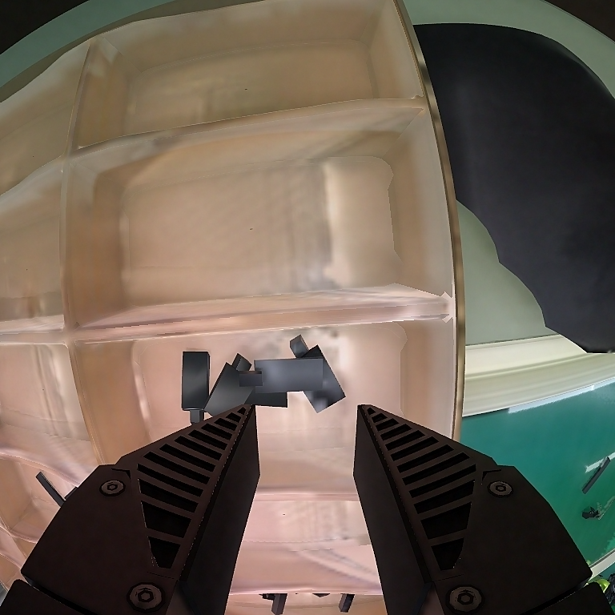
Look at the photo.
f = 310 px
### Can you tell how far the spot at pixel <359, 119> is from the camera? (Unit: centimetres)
10 centimeters

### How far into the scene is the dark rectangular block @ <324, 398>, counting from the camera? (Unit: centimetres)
14 centimeters

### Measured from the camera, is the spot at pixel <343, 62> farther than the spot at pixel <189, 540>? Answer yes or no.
yes

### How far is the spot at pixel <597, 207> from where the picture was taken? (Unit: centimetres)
10 centimeters

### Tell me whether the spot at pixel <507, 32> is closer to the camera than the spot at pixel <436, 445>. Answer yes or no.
no

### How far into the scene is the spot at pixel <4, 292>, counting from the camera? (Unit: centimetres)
14 centimeters

